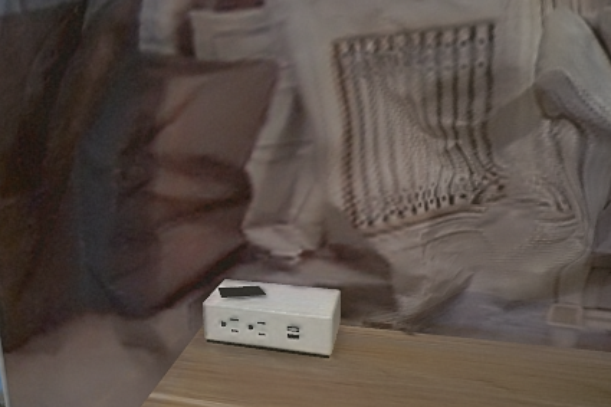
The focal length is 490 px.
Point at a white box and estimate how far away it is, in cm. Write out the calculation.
Pixel: (302, 327)
Endpoints: (202, 311), (339, 324)
Size in the image = sqrt((339 - 202)**2 + (324 - 311)**2) = 138 px
Actual size ~ 14.6 cm
Depth = focal length * actual size / size in the image = 490 * 14.6 / 138 = 51.8 cm
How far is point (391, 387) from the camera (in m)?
0.449
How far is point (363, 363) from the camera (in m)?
0.489
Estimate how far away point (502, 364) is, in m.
0.478
